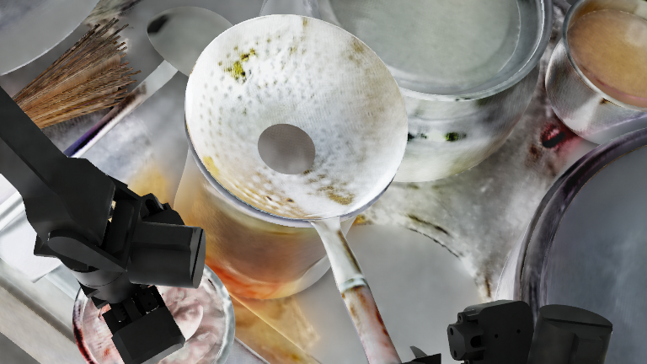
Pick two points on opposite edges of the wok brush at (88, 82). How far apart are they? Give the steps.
Physical span ≈ 8.3 cm
Endpoints: (63, 53), (109, 106)
Span in the image = √((109 - 63)² + (106 - 53)²) = 70 px
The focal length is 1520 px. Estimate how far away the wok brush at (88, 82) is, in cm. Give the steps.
Depth = focal length × physical span / span in the image = 1520 × 8.3 / 70 = 180.2 cm
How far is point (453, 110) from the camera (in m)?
1.766
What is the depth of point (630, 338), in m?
1.747
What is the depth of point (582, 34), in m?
1.906
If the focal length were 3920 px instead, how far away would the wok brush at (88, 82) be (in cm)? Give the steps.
Depth = focal length × physical span / span in the image = 3920 × 8.3 / 70 = 464.8 cm
